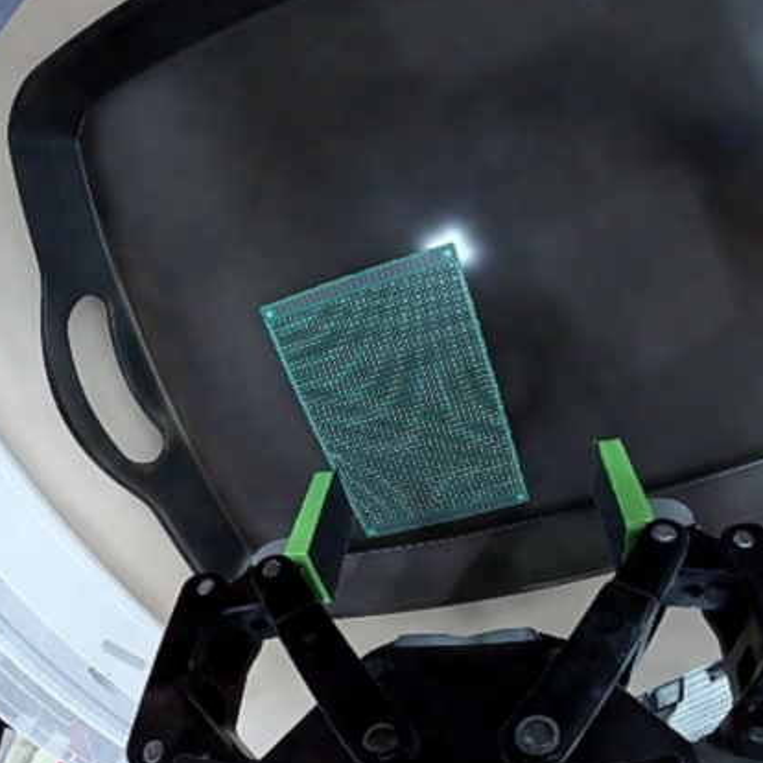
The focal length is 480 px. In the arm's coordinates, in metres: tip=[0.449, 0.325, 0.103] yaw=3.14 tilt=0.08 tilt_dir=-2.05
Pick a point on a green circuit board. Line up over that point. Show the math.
Green circuit board: pixel (397, 373)
Going straight down, the gripper lands at: (465, 410)
Error right in the image ≈ -0.024 m
Error up in the image ≈ 0.020 m
Image right, in the arm's axes = (cos(yaw), sin(yaw)) = (cos(3.14), sin(3.14)) = (-1.000, 0.002)
Image up, in the arm's axes = (-sin(yaw), cos(yaw)) = (-0.002, -1.000)
Move = error right × image right + error up × image up = -0.024 × (-1.000, 0.002) + 0.020 × (-0.002, -1.000) = (0.024, -0.020) m
Goal = tip + move = (0.449, 0.325) + (0.024, -0.020) = (0.473, 0.305) m
Distance to move = √(0.024² + (-0.020)²) = 0.031 m
Lined up already (within 0.02 m)? 0.031 ≥ 0.02, so no
